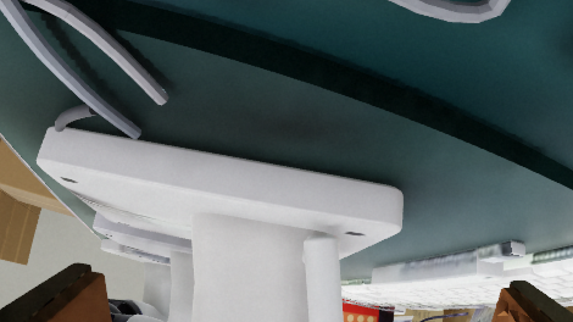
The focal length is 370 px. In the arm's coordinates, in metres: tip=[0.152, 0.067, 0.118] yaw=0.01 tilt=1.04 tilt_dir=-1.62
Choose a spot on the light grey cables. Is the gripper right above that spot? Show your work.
Light grey cables: at (37, 42)
Going straight down, the gripper lands at: (334, 41)
Gap right in the picture ≈ -0.065 m
Gap up in the picture ≈ 0.015 m
Picture right, in the arm's axes = (cos(yaw), sin(yaw)) = (cos(0.01), sin(0.01)) = (1.000, 0.010)
Picture up, in the arm's axes = (-sin(yaw), cos(yaw)) = (-0.010, 1.000)
Move = gap right * picture right + gap up * picture up = -0.065 * (1.000, 0.010) + 0.015 * (-0.010, 1.000) = (-0.065, 0.014) m
Goal = tip + move = (0.152, 0.067) + (-0.065, 0.014) = (0.087, 0.081) m
Distance to move = sqrt((-0.065)^2 + 0.014^2) = 0.066 m
Lined up (within 0.02 m)? 0.066 >= 0.02, so no
